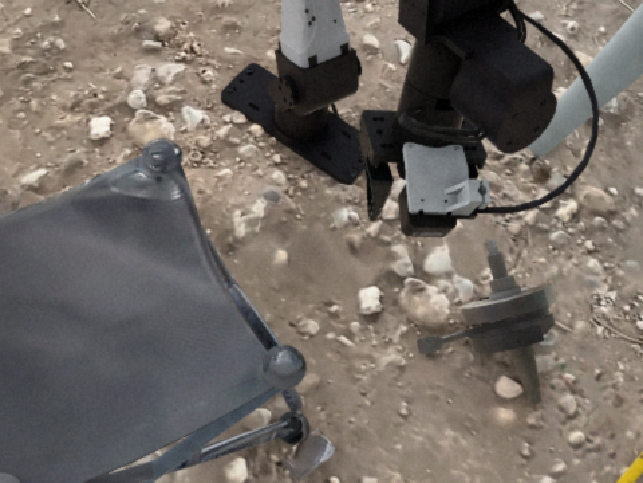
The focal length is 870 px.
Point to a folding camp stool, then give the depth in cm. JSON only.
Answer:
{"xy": [90, 293], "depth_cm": 77.0}

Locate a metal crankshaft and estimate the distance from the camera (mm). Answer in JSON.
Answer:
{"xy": [529, 314], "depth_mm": 933}

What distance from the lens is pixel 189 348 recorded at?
0.745 meters

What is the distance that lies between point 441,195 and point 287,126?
0.350 m

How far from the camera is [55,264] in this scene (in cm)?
77.4

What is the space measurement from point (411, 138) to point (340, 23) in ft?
0.712

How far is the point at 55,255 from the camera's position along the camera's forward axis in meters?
0.777

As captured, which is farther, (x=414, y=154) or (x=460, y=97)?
(x=414, y=154)

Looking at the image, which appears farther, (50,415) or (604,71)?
(604,71)

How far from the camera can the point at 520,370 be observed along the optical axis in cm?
92.4

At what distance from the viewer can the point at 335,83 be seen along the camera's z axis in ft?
3.070

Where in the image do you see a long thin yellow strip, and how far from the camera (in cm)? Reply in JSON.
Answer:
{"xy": [627, 478], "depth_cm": 89.7}

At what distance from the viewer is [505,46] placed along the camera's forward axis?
2.143 ft

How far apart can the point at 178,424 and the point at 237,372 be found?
65mm

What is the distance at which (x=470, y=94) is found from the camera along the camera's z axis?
66.5 cm

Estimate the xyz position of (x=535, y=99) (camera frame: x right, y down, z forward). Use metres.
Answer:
(0.156, -0.104, 0.647)

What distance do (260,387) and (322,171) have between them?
1.254 ft

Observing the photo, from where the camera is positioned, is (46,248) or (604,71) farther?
(604,71)

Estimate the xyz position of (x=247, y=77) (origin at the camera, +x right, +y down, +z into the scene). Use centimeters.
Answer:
(-9.2, -20.3, 107.8)

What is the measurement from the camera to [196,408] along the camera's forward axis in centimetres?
71.4
